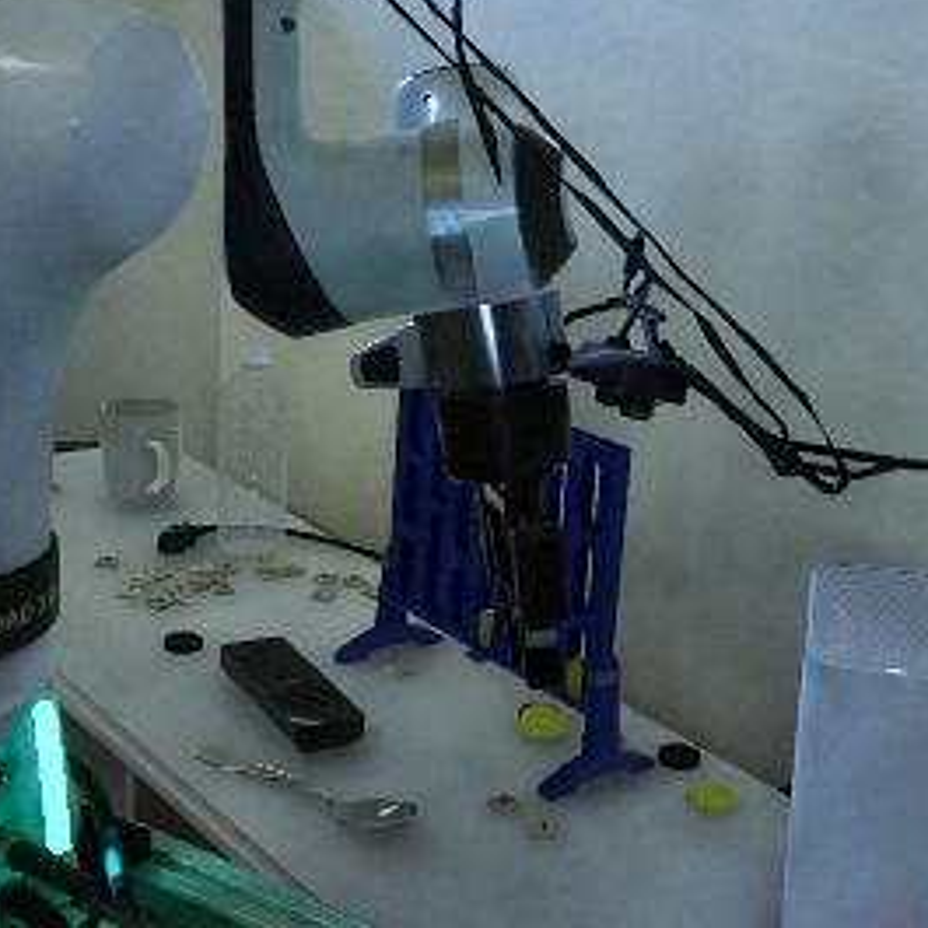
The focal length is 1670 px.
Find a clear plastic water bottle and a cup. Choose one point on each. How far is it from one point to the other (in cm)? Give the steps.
Clear plastic water bottle: at (243, 485), depth ≈ 155.9 cm
Cup: at (131, 428), depth ≈ 166.2 cm
Gap across the image ≈ 13.7 cm
Depth gap = 166.2 - 155.9 = 10.3 cm
Total distance = √(gap across the image² + depth gap²) = √(13.7² + 10.3²) = 17.1 cm
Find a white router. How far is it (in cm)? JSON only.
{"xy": [863, 709], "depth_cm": 95.3}
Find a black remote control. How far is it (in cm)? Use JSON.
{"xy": [295, 705], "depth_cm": 121.6}
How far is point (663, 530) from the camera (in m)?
1.349
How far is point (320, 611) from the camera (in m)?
1.465
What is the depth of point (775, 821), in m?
1.155
